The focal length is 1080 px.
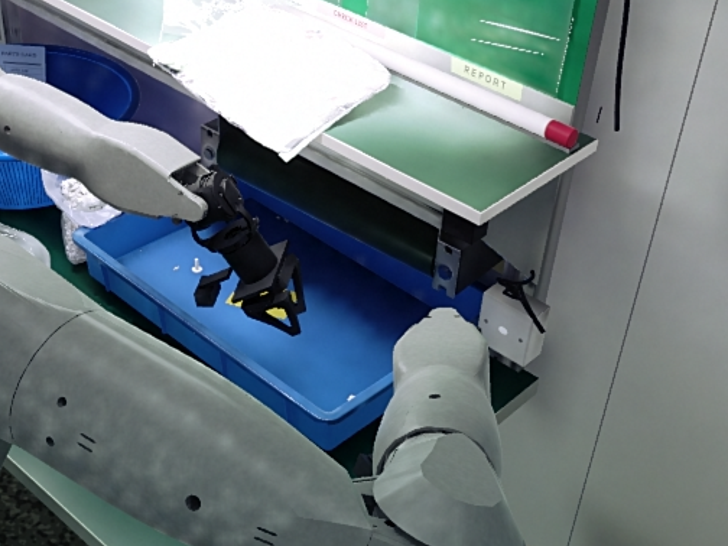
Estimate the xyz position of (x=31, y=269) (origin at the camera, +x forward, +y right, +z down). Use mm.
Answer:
(803, -248, -3)

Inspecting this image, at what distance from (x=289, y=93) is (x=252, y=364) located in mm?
363

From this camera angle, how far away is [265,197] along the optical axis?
1.89m

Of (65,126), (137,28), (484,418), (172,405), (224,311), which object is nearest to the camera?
(172,405)

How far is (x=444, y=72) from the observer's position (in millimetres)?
1415

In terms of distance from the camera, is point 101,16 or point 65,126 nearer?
point 65,126

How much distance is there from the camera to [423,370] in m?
0.96

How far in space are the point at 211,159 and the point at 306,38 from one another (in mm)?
350

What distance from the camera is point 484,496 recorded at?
70.2 centimetres

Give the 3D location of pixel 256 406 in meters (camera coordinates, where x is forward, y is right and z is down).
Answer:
(0.724, -0.072, 0.090)

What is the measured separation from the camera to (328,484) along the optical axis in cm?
68.3

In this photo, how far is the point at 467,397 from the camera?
885 mm

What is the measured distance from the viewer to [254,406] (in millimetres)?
723

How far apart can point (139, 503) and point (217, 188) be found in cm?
69.1

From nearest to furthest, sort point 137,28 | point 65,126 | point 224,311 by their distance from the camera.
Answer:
1. point 65,126
2. point 137,28
3. point 224,311

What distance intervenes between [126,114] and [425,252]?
2.059 feet

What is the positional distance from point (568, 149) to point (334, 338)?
0.48 metres

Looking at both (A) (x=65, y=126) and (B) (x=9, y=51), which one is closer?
(A) (x=65, y=126)

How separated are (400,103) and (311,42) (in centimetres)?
15.5

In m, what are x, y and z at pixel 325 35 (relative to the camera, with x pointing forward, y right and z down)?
(1.469, -0.052, -0.325)

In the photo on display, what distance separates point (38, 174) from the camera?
176.8 centimetres

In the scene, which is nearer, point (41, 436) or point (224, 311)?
point (41, 436)

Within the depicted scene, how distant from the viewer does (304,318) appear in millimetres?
1644
